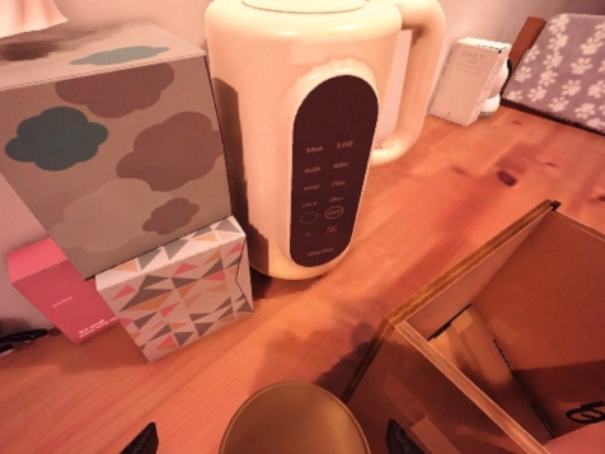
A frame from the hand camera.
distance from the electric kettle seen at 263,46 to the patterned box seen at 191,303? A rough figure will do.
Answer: ~20 centimetres
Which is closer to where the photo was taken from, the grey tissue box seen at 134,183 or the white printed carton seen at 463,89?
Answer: The grey tissue box
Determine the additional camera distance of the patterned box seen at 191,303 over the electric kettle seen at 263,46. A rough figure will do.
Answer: ~7 centimetres
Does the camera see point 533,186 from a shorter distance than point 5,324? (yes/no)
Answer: No
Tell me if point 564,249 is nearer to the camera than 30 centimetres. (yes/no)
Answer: Yes
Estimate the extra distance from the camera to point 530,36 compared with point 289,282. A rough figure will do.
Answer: ~36 centimetres
